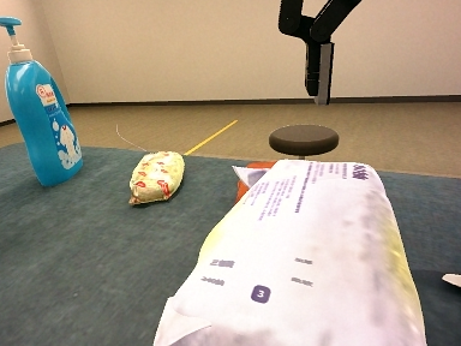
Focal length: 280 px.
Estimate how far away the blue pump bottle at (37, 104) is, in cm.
47.8
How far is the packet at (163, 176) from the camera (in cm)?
45.6
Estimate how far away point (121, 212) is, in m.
0.41
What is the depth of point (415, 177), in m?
0.40
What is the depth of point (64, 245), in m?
0.35
